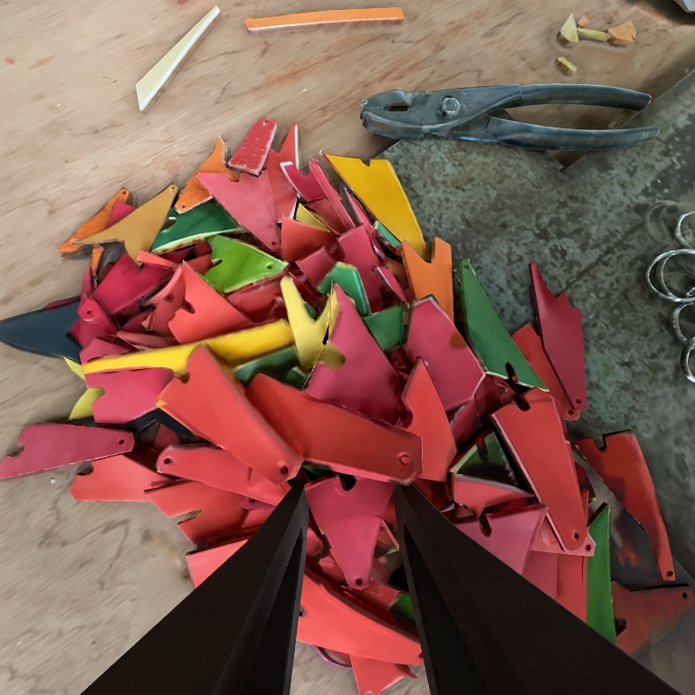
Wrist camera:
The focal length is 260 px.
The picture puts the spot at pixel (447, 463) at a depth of 10 centimeters.
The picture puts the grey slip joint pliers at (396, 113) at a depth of 14 centimeters.
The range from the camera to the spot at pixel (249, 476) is 11 centimeters.
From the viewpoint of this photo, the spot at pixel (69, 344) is 14 centimeters away.
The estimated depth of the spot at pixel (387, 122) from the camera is 14 centimeters.
